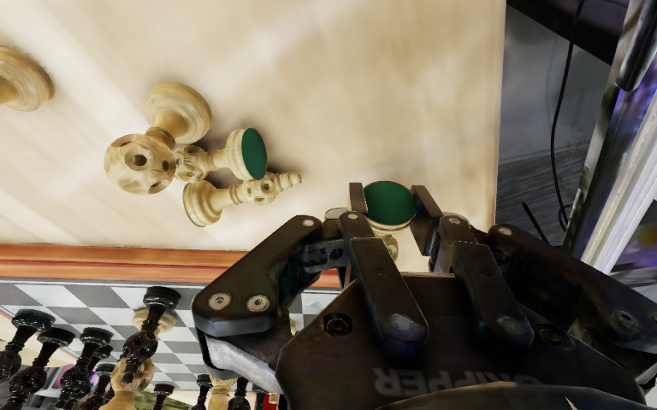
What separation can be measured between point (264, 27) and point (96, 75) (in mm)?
87

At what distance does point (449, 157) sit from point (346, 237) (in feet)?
0.33

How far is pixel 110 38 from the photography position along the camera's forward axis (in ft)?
0.44

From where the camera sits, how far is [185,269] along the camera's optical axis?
238 mm

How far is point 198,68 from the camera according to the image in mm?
144

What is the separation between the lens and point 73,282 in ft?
0.81

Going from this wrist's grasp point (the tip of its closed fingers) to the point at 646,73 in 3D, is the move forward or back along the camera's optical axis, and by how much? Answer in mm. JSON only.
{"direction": "forward", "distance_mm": 93}

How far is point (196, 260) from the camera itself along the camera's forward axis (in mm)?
238

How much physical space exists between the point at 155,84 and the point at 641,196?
0.47 meters

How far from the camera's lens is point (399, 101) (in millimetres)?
154

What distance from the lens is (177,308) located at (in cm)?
28.0

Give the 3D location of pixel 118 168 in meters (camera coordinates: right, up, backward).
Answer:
(-0.080, 0.014, -0.115)

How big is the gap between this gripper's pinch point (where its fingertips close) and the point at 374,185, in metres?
0.01

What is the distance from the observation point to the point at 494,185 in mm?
195

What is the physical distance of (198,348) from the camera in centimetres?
35.2

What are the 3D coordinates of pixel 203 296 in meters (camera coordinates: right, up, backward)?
(-0.034, -0.025, -0.082)

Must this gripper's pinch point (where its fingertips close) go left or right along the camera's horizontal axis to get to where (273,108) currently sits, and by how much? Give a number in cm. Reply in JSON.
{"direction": "left", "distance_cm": 5.9}

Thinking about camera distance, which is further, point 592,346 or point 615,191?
point 615,191

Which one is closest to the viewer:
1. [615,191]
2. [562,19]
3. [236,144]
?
[236,144]

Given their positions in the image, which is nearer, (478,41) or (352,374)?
(352,374)

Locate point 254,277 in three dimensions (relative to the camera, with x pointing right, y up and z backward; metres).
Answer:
(-0.022, -0.021, -0.090)

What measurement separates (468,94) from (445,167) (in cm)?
4.6

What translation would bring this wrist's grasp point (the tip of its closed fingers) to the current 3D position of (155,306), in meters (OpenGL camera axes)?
(-0.171, -0.086, -0.075)

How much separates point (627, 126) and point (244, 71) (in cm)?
37.0

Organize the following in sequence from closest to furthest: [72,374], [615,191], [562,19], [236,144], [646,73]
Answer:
[236,144] < [646,73] < [72,374] < [615,191] < [562,19]
